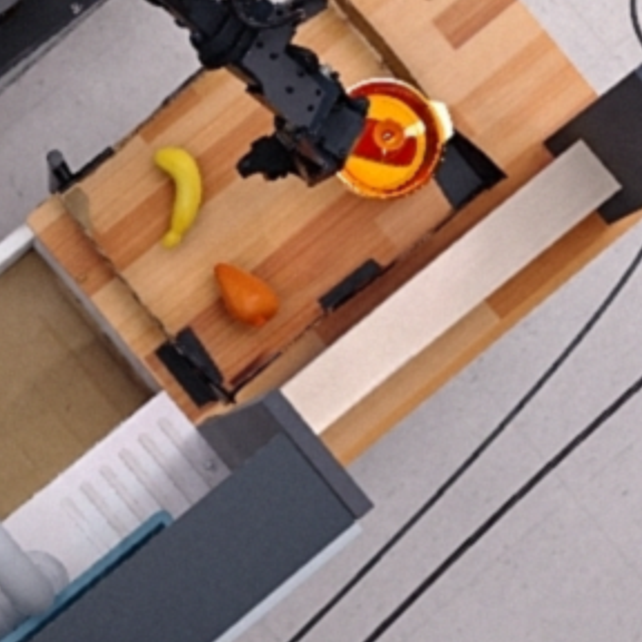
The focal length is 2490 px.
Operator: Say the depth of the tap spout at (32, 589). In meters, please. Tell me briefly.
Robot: Somewhere near 1.58m.
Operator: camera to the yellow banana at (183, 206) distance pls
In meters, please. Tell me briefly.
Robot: I'd say 1.81m.
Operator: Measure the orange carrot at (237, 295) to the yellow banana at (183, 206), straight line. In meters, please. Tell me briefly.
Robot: Somewhere around 0.08m.
